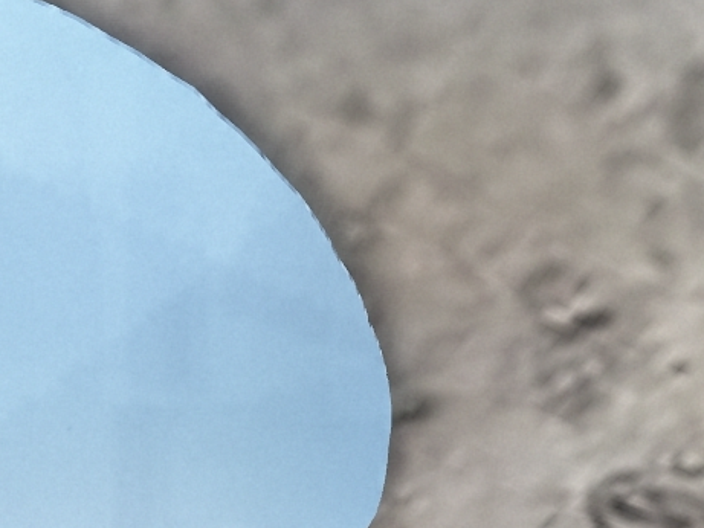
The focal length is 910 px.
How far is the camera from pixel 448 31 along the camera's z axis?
9.0 centimetres

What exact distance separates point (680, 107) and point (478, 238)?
26 millimetres

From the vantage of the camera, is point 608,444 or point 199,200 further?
point 608,444

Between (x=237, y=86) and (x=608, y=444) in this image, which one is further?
(x=608, y=444)

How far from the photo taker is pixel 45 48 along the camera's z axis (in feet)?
0.284

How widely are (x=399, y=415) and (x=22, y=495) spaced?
0.049 metres

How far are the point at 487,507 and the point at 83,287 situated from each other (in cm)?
6.2

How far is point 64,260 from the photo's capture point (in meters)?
0.098

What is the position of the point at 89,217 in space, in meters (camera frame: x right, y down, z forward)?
(-0.028, -0.005, 0.096)

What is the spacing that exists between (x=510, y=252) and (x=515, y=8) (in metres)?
0.028

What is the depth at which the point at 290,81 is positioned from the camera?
9.2cm

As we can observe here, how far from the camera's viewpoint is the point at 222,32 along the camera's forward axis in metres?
0.089

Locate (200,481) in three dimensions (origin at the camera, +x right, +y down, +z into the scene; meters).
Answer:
(-0.019, 0.028, 0.116)

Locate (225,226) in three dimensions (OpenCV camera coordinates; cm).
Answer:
(-1.4, -0.4, 9.7)

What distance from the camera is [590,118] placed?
95mm

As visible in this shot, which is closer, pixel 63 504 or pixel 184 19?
pixel 184 19

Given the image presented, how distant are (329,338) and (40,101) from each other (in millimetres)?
40

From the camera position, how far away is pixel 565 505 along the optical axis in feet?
0.410

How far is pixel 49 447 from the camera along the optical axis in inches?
4.41

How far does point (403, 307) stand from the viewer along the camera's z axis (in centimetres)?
10.7

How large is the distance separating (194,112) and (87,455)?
4.8cm
